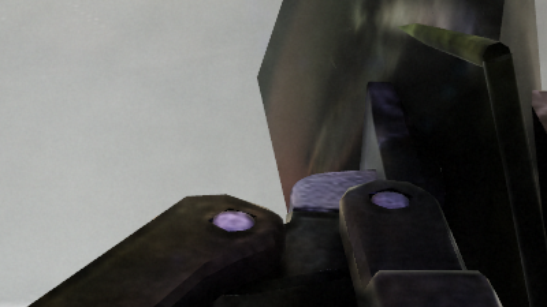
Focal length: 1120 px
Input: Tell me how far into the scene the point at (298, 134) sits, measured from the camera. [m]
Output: 0.220 m.
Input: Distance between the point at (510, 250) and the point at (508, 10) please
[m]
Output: 0.032 m.
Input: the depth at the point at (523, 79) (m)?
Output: 0.156 m.
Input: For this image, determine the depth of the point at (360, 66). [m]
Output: 0.184 m.
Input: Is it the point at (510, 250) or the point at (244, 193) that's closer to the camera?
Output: The point at (510, 250).
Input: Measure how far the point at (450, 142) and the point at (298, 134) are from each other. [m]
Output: 0.075 m.
